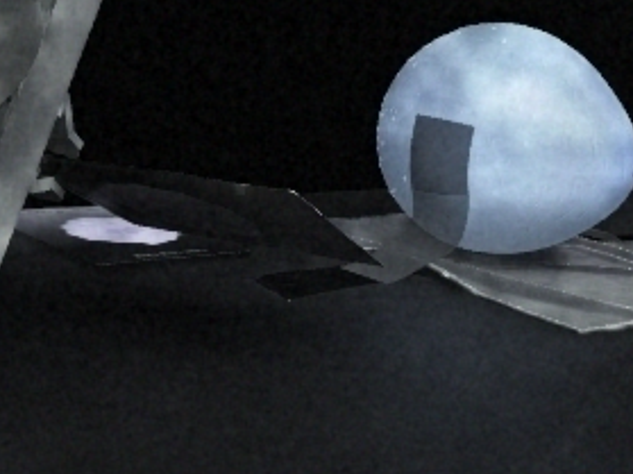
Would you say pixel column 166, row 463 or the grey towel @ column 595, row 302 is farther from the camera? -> The grey towel @ column 595, row 302, by depth.
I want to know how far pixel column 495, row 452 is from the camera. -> 51.2 centimeters from the camera.
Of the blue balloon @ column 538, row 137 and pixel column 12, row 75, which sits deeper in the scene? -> Probably the blue balloon @ column 538, row 137.
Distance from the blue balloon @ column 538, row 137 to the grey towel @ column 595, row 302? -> Straight line: 12.3 centimeters.
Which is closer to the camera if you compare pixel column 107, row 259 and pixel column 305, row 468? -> Pixel column 305, row 468 is nearer the lens.
